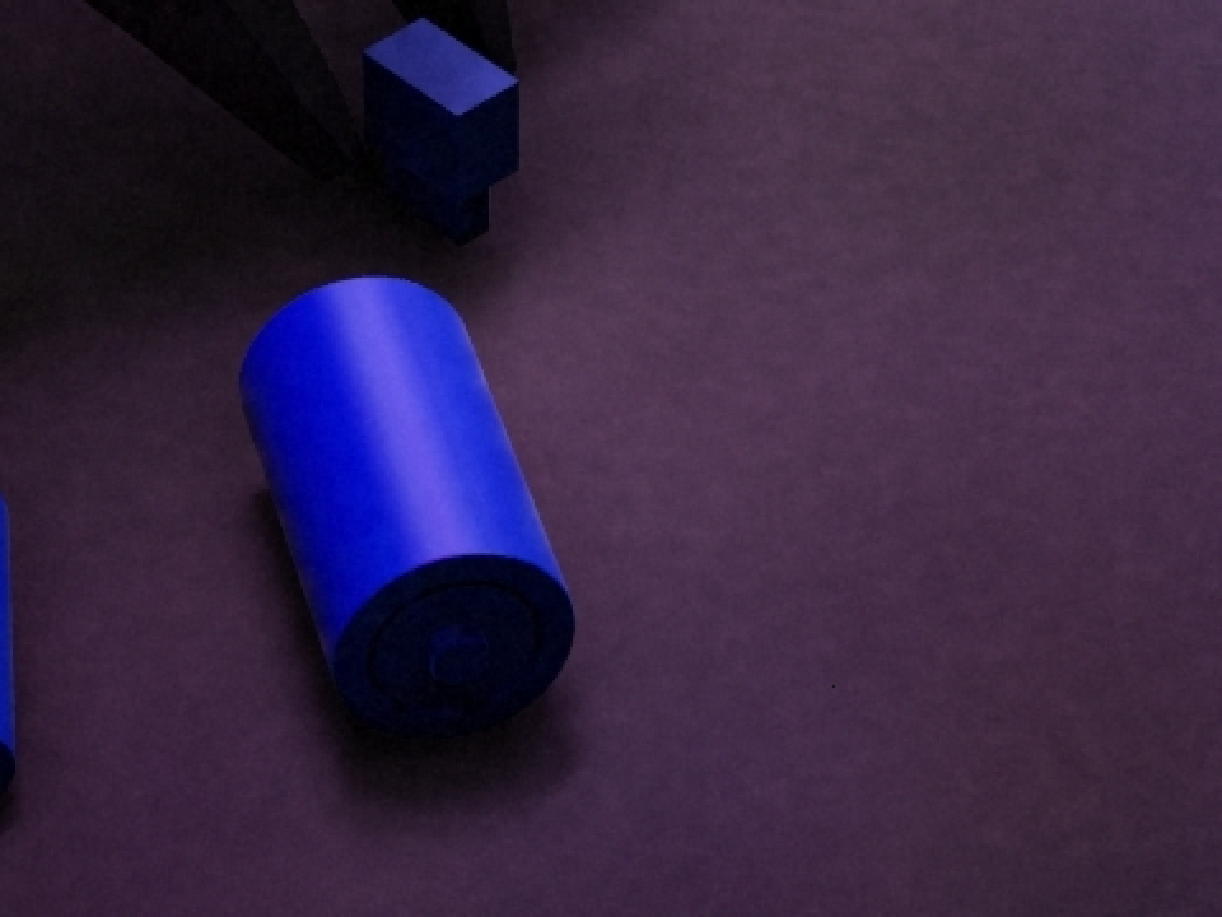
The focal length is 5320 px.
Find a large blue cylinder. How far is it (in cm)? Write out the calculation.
Pixel: (375, 554)
Edges: (315, 288), (486, 728)
Apparent size = √((486 − 315)² + (728 − 288)²) = 472 px
Actual size ≈ 6.6 cm
Distance from the camera = focal length × actual size / apparent size = 5320 × 6.6 / 472 = 74.4 cm
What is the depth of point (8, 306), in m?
0.775
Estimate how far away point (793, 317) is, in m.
0.770
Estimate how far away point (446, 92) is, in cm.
76.7
